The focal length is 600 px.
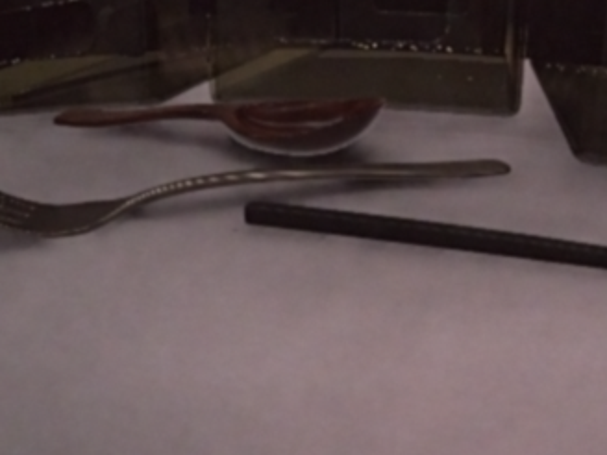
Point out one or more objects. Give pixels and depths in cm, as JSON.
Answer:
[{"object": "smoky plastic basket", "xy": [456, 61], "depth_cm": 25.1}, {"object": "silver fork", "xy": [13, 208], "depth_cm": 16.5}, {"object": "brown wooden spoon", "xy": [321, 121], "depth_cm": 23.1}]

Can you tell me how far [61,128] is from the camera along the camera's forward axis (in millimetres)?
286

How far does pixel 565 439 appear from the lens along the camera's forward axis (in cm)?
7.7

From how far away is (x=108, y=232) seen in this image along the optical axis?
6.27 inches

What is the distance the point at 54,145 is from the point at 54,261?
0.131 meters

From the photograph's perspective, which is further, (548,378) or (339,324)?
(339,324)

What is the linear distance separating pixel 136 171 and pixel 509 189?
12.8 centimetres

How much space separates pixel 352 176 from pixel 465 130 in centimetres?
8.9

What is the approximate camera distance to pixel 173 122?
10.87 inches

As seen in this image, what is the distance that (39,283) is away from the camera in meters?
0.133

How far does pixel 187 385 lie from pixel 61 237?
82 millimetres

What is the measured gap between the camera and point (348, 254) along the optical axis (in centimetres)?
13.9

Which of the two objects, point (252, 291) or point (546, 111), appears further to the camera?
point (546, 111)

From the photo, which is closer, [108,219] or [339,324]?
[339,324]

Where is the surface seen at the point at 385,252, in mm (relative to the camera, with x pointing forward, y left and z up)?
(139, -19, -6)

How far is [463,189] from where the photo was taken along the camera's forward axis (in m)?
0.177

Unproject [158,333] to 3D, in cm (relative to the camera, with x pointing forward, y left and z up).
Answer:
(11.1, 2.8, -2.0)

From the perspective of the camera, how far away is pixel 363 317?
0.370 ft
